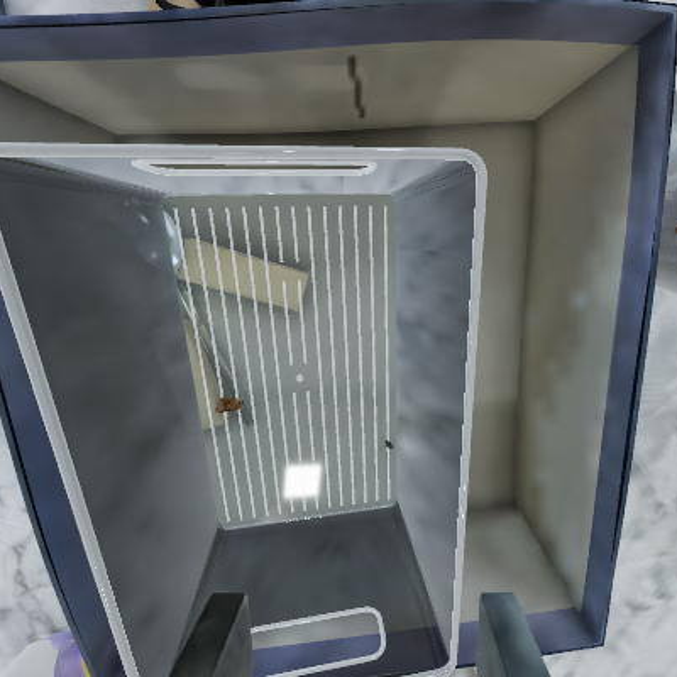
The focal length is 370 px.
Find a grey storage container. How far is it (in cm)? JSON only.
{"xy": [366, 322], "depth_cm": 25.6}
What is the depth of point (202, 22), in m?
0.125
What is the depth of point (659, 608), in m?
0.368
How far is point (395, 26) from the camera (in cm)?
13.7
